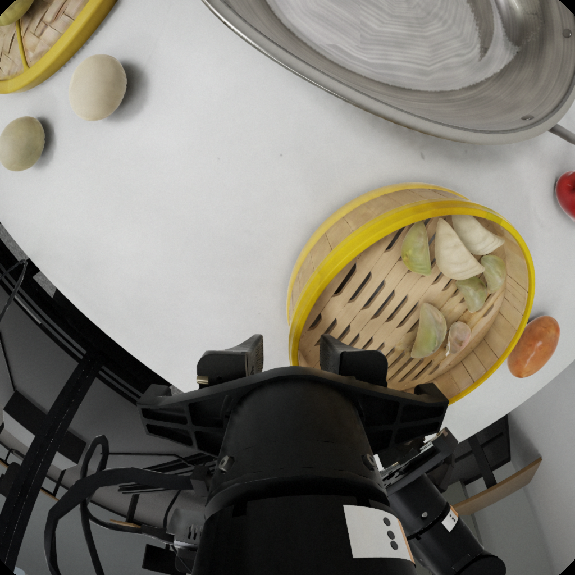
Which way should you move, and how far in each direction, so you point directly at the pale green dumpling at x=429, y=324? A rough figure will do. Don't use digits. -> right eleven centimetres, up one centimetre
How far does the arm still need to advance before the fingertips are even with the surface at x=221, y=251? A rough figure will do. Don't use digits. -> four centimetres
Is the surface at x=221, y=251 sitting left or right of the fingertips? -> left
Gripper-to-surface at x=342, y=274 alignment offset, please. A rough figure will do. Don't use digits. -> right four centimetres, up five centimetres
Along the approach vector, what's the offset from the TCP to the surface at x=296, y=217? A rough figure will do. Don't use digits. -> three centimetres
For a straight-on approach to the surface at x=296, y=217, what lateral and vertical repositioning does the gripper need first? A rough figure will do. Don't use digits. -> right zero centimetres, up nine centimetres
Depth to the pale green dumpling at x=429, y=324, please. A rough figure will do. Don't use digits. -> twenty centimetres
